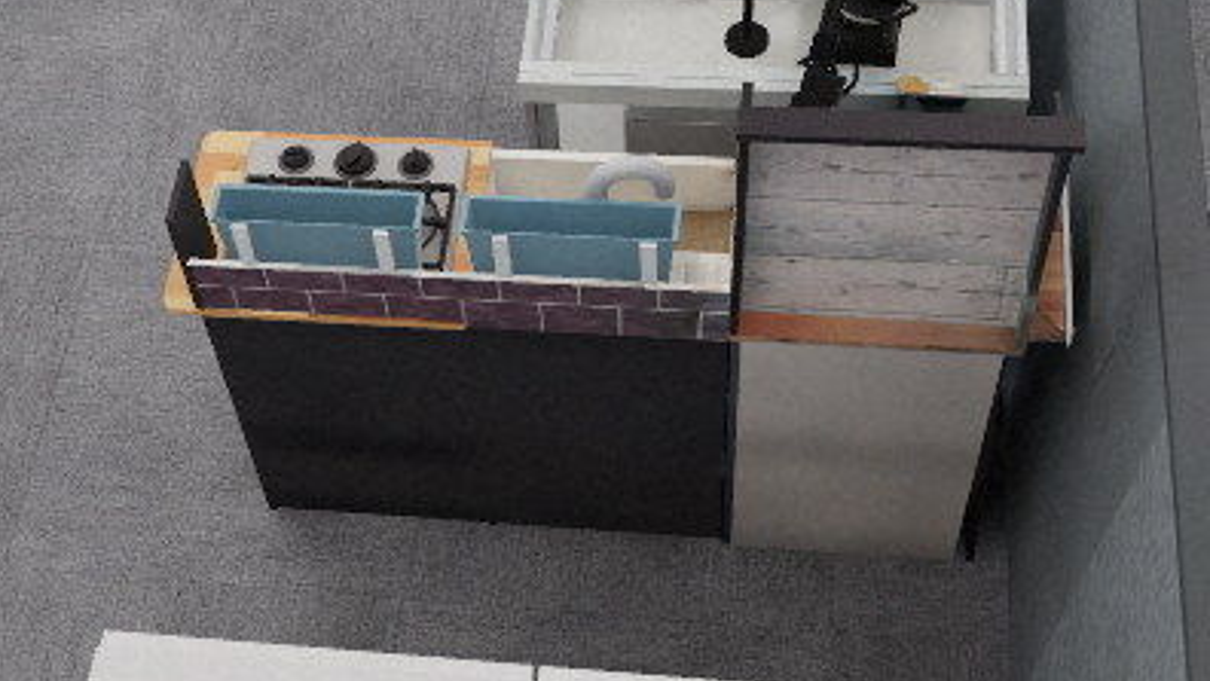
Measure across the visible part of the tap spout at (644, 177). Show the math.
Physical size: about 9.7 cm
Endpoints: (590, 176), (674, 179)
Apparent size = sqrt((674 - 590)^2 + (179 - 176)^2) = 84 px
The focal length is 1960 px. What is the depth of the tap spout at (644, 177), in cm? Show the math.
Depth = focal length * physical size / apparent size = 1960 * 9.7 / 84 = 226.3 cm
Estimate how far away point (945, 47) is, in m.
2.62
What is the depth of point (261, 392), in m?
2.62
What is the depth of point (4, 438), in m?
3.02
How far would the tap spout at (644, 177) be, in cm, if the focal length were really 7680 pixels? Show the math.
Depth = focal length * physical size / apparent size = 7680 * 9.7 / 84 = 886.9 cm
